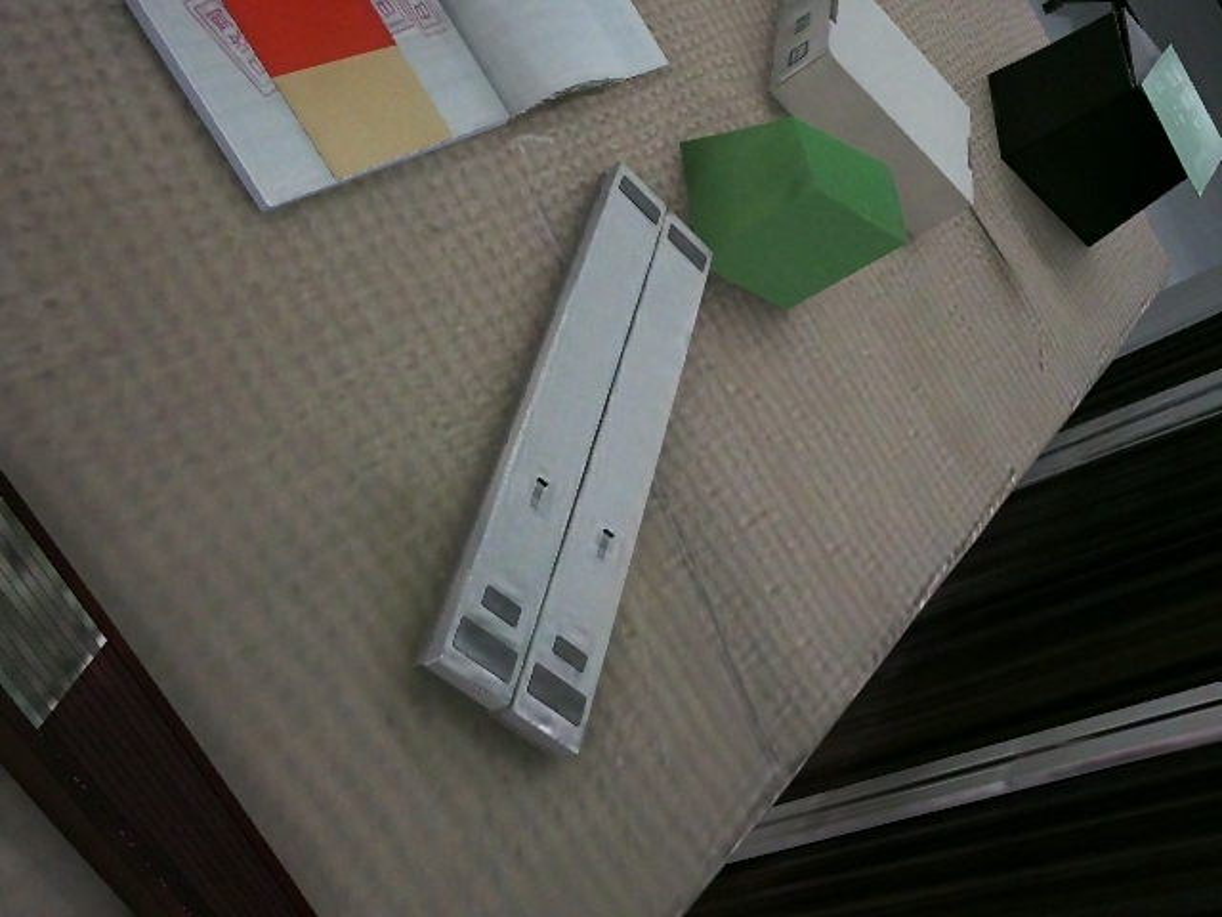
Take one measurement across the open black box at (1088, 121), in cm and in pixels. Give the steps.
Actual span ≈ 13.4 cm
Endpoints: (1049, 44), (1136, 213)
Span in pixels = √((1136 − 1049)² + (213 − 44)²) = 190 px
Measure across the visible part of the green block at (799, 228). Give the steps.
Actual span ≈ 8.5 cm
Endpoints: (774, 120), (815, 295)
Span in pixels = √((815 − 774)² + (295 − 120)²) = 180 px
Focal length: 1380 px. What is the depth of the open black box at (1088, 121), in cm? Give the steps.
Depth = focal length × actual span / span in pixels = 1380 × 13.4 / 190 = 97.3 cm
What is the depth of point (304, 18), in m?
0.48
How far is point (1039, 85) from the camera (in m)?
0.95
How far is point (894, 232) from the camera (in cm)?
60.9
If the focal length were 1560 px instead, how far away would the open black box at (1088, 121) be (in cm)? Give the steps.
Depth = focal length × actual span / span in pixels = 1560 × 13.4 / 190 = 110.0 cm
